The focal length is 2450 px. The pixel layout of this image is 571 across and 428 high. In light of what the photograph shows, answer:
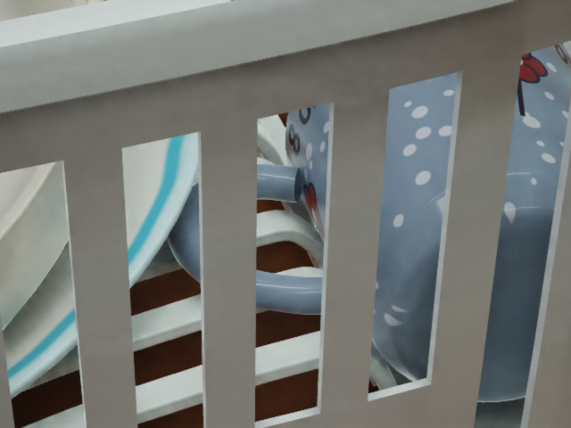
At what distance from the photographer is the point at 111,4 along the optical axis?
383 millimetres

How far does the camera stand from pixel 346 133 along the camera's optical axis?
416 millimetres

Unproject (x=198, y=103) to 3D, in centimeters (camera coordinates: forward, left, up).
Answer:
(40.2, 1.4, 1.8)

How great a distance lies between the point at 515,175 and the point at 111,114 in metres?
0.12

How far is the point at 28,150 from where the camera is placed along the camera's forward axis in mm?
399

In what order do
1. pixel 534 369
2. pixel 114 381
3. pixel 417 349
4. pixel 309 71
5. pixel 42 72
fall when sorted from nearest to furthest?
pixel 42 72 → pixel 309 71 → pixel 114 381 → pixel 534 369 → pixel 417 349

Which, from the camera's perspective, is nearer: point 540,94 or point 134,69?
point 134,69

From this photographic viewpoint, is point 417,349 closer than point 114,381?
No

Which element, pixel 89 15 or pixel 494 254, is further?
pixel 494 254

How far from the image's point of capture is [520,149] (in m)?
0.50

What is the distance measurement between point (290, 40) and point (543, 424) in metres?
0.13

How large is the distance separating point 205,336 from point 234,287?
1.2 cm

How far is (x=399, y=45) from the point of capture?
1.338 feet

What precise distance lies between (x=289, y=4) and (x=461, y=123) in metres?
0.05

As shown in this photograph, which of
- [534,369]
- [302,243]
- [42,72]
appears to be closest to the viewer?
[42,72]

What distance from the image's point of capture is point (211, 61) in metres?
0.39

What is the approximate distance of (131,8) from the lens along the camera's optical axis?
0.38 metres

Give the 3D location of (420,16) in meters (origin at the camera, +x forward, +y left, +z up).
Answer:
(0.395, -0.022, 0.032)

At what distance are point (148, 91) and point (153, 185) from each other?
0.437 ft

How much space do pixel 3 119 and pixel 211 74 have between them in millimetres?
35

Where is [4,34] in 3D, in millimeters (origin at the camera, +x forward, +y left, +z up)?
(378, 43, 28)

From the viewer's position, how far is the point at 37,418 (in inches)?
22.09

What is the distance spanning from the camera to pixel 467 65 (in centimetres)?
41.6
